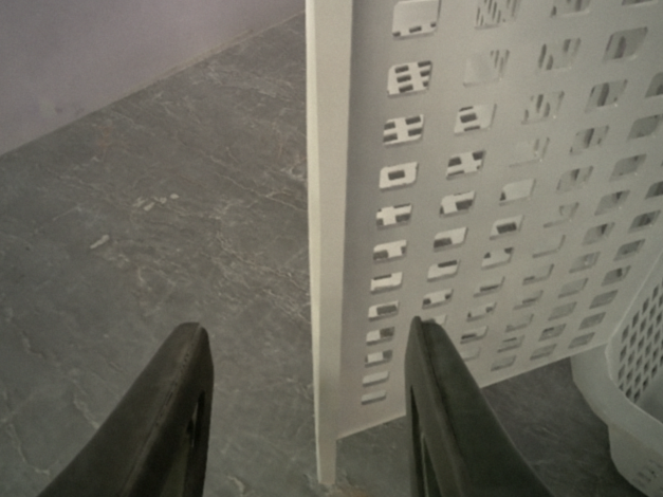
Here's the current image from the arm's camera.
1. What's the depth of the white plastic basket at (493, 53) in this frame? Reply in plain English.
I'd say 324mm.
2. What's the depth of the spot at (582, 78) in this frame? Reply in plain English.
I'd say 113mm.
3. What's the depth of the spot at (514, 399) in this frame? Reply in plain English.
I'd say 360mm.
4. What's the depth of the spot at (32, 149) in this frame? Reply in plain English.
I'd say 556mm.
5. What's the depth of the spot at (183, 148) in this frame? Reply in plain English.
I'd say 543mm.
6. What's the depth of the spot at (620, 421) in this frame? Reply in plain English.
I'd say 237mm.
